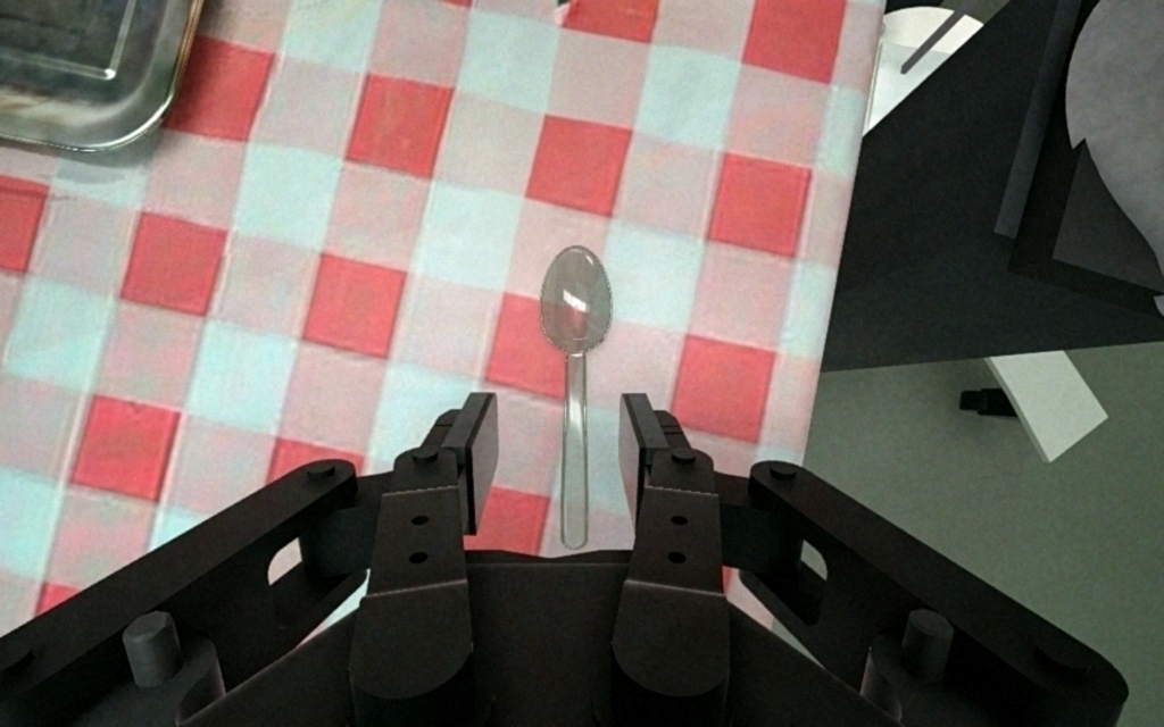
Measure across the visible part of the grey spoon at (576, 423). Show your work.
Actual size ≈ 12.7 cm
Edge pixels: (576, 245), (576, 549)
Apparent size = 549 - 245 = 304 px
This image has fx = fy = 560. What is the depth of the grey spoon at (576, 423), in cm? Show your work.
Depth = focal length * actual size / apparent size = 560 * 12.7 / 304 = 23.4 cm
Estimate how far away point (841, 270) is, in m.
0.40
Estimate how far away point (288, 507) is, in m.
0.09
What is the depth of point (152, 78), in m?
0.23
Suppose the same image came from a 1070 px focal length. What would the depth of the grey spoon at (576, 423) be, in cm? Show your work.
Depth = focal length * actual size / apparent size = 1070 * 12.7 / 304 = 44.7 cm
